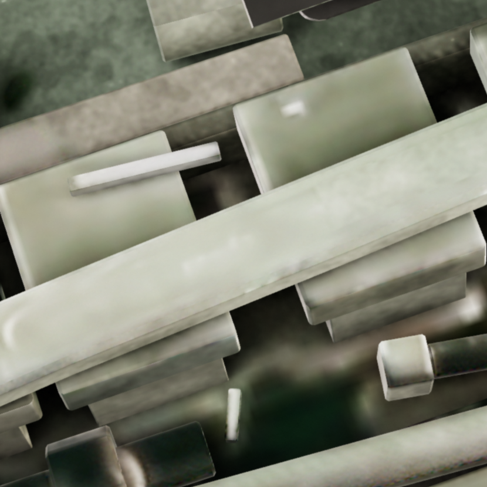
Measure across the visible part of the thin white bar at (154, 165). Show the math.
Actual span ≈ 3.7 cm
Edges: (68, 187), (219, 150)
Span in the image = sqrt((219 - 68)^2 + (187 - 150)^2) = 155 px
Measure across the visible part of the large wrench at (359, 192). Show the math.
Actual span ≈ 2.3 cm
Edges: (346, 159), (382, 248)
Span in the image = sqrt((382 - 346)^2 + (248 - 159)^2) = 96 px
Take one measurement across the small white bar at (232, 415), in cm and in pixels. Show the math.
Actual span ≈ 1.4 cm
Edges: (230, 442), (235, 388)
Span in the image = sqrt((235 - 230)^2 + (442 - 388)^2) = 54 px
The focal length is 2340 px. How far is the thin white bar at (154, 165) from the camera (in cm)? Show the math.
Distance = focal length * actual span / span in the image = 2340 * 3.7 / 155 = 55.9 cm
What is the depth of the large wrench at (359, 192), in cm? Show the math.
Distance = focal length * actual span / span in the image = 2340 * 2.3 / 96 = 56.1 cm
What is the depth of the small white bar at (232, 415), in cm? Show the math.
Distance = focal length * actual span / span in the image = 2340 * 1.4 / 54 = 60.7 cm
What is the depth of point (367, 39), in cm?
62.8
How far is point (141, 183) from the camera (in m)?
0.567
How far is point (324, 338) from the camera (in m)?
0.585
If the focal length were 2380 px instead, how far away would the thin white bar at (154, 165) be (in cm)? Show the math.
Distance = focal length * actual span / span in the image = 2380 * 3.7 / 155 = 56.8 cm
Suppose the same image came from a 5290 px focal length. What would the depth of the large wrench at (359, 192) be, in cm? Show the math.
Distance = focal length * actual span / span in the image = 5290 * 2.3 / 96 = 126.7 cm
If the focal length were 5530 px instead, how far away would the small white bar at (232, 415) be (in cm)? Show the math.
Distance = focal length * actual span / span in the image = 5530 * 1.4 / 54 = 143.4 cm
